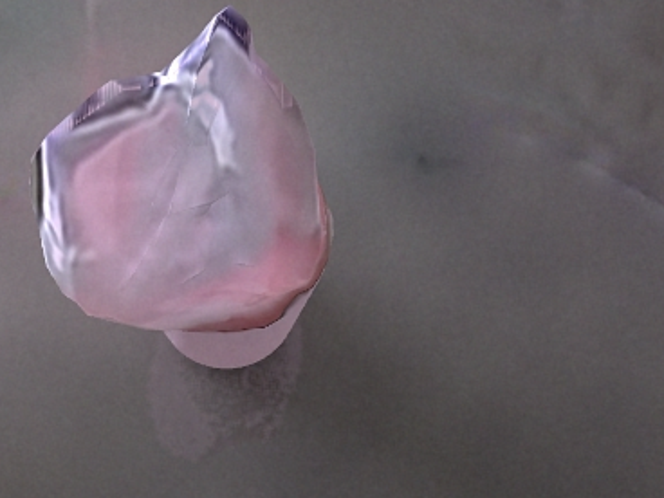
Operator: is pixel <192, 206> further away than 0.2 meters from cam
Reply YES or NO.
Robot: YES
Operator: is pixel <199, 134> further away than 0.4 meters from cam
Reply YES or NO.
Robot: YES
Operator: is pixel <300, 262> further away than 0.29 meters from cam
Reply YES or NO.
Robot: YES
